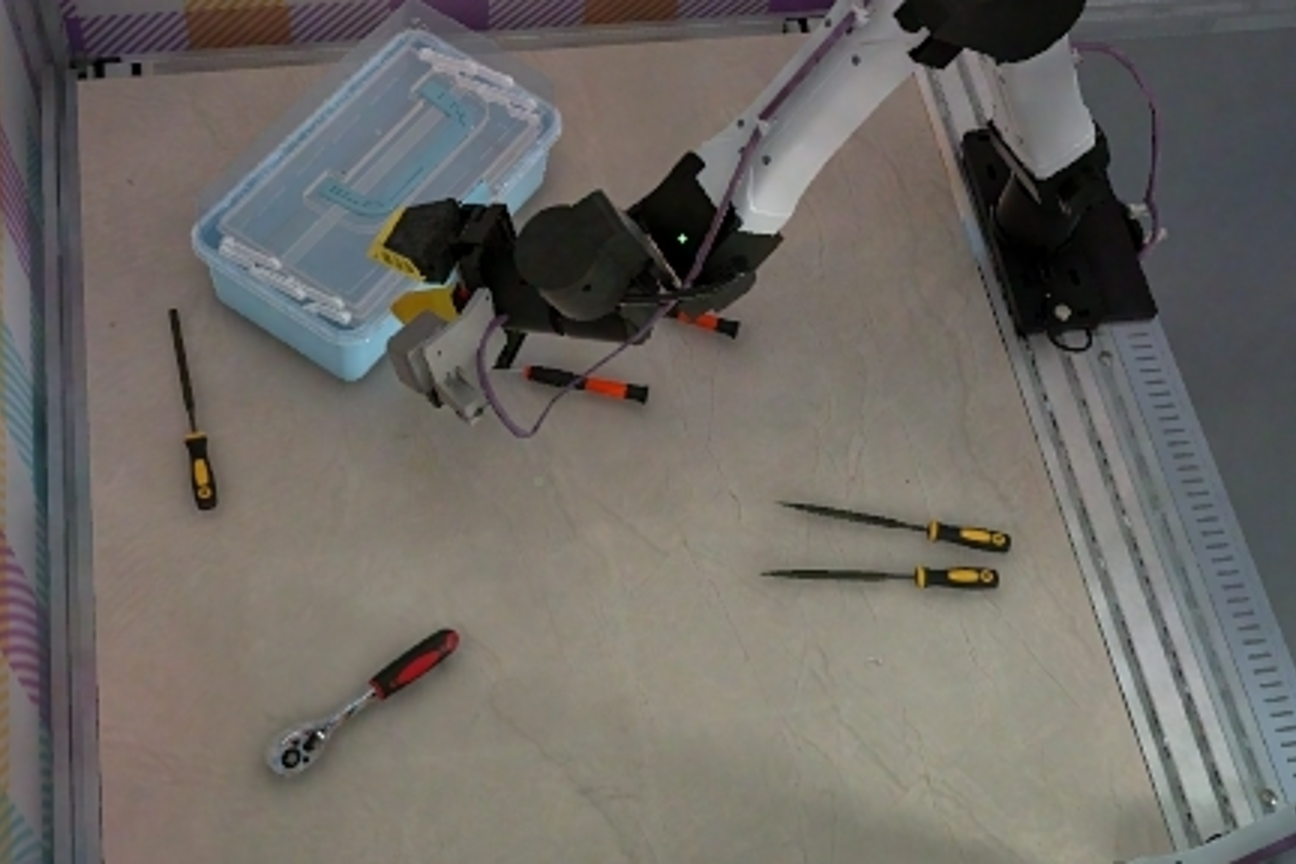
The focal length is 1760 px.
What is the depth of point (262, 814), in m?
1.137
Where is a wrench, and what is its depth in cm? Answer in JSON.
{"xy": [427, 652], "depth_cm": 118.5}
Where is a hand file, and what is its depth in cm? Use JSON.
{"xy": [205, 490], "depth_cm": 123.9}
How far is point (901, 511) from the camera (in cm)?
130.0
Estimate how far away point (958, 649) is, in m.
1.247
